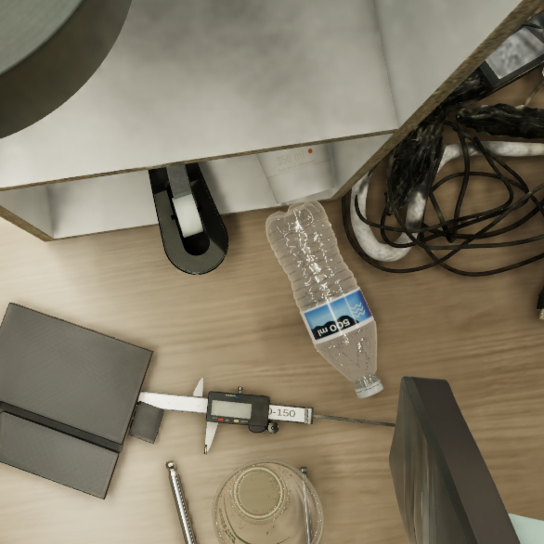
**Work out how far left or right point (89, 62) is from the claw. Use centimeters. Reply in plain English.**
2.4cm left to line up with point (89, 62).

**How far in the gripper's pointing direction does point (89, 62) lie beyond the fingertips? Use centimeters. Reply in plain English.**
It's 12.4cm.

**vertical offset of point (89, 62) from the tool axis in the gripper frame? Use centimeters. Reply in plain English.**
Estimate: 0.6cm up.

